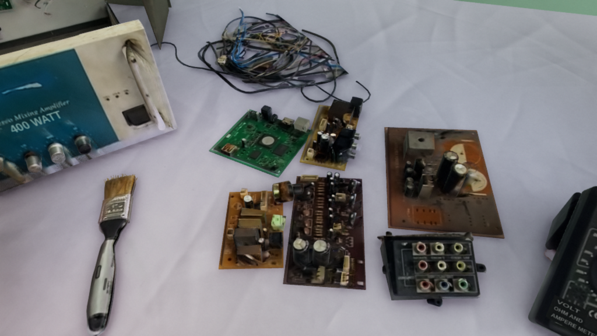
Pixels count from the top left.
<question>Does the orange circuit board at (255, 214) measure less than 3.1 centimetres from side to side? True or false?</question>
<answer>False.</answer>
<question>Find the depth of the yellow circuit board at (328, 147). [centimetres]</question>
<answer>45.8</answer>
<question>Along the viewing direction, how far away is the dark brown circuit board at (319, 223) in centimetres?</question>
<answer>39.3</answer>
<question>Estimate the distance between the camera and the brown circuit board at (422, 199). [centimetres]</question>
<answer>41.2</answer>
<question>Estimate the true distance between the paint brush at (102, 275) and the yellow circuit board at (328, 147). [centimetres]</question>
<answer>27.3</answer>
